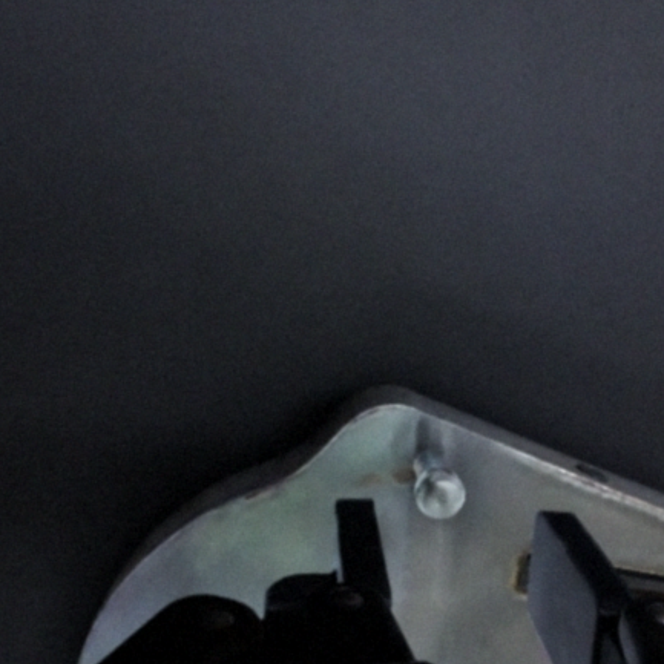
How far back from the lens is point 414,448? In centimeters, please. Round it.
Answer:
22 centimeters.
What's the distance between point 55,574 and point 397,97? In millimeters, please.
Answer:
166 millimeters.
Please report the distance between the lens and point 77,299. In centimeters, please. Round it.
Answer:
23 centimeters.
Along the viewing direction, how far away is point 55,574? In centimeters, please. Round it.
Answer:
25 centimeters.
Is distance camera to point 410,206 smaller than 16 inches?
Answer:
Yes.
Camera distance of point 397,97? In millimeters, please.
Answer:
225 millimeters.
